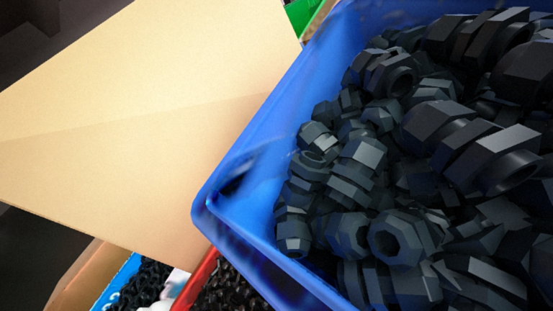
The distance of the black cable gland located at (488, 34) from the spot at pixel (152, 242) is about 9.6 inches.
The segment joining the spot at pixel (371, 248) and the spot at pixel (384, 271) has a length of 0.4 inches.
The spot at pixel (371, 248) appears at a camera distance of 2.7 inches.
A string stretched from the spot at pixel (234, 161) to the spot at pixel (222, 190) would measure 0.6 inches.
